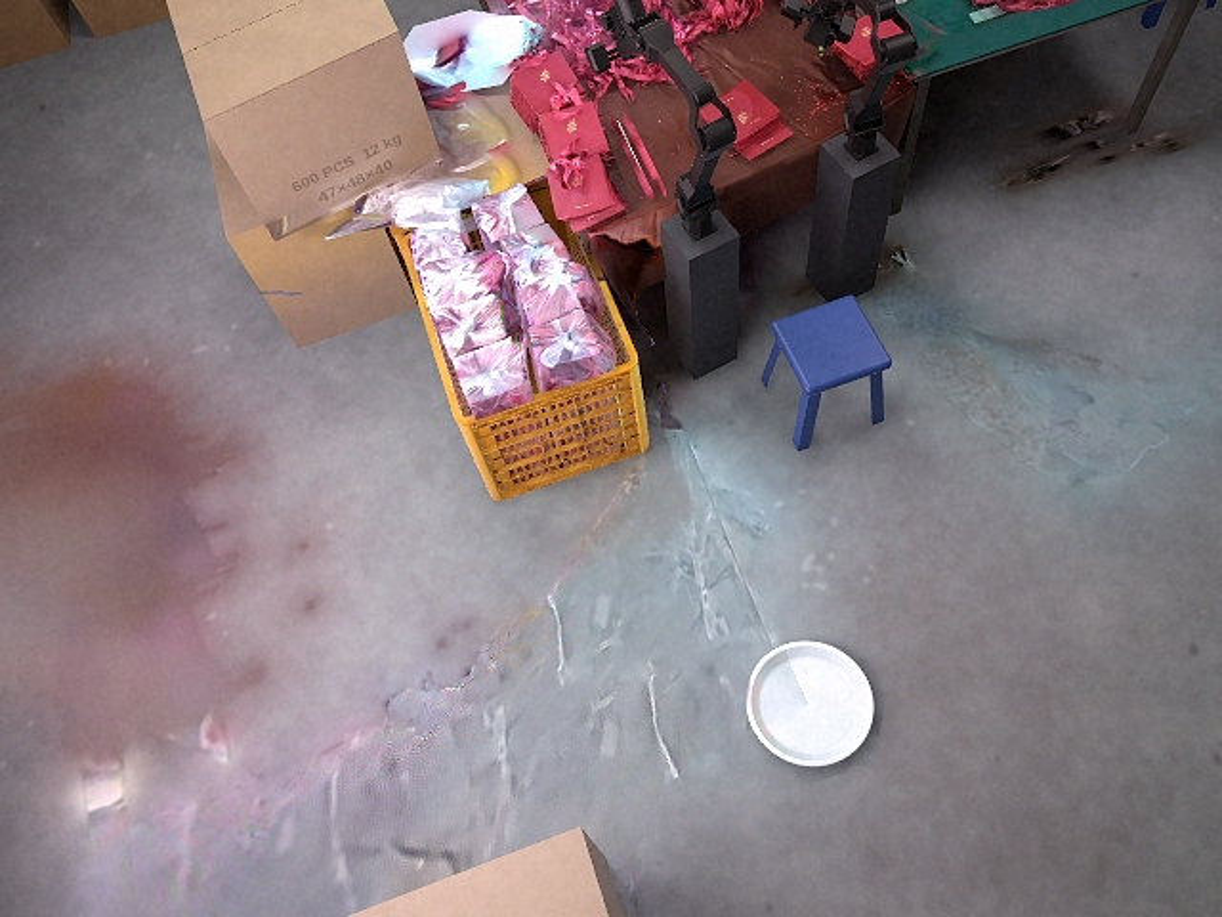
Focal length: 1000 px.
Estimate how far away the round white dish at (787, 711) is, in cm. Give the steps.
Real span ≈ 29.0 cm
Edge pixels: (747, 703), (874, 703)
Span in the image = 874 − 747 = 127 px
Distance from the camera = focal length × real span / span in the image = 1000 × 29.0 / 127 = 228.3 cm
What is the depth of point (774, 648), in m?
2.433
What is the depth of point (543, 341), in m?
2.301
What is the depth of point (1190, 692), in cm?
229.1
